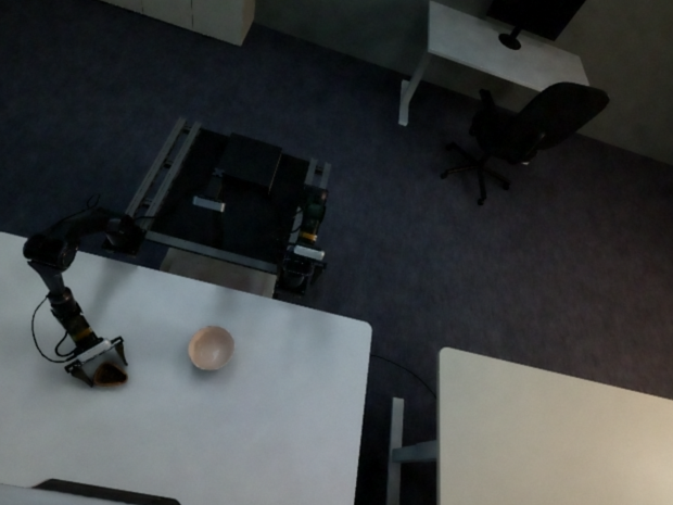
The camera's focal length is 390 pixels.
Which is nearer in depth, the brown bowl at [96, 376] or pixel [308, 356]? Use a full sentence. Answer: Between the brown bowl at [96, 376] and pixel [308, 356], the one that comes first in depth is the brown bowl at [96, 376].
how far away is the beige bowl at [213, 341] from the camera in this shot
No need to be exact. Use a full sentence. Answer: From the look of it, the beige bowl at [213, 341] is 1.3 m from the camera.
Tell which is farther away: pixel [341, 285] or pixel [487, 500]. Use a full sentence. Answer: Of the pair pixel [341, 285] and pixel [487, 500], the one farther out is pixel [341, 285].
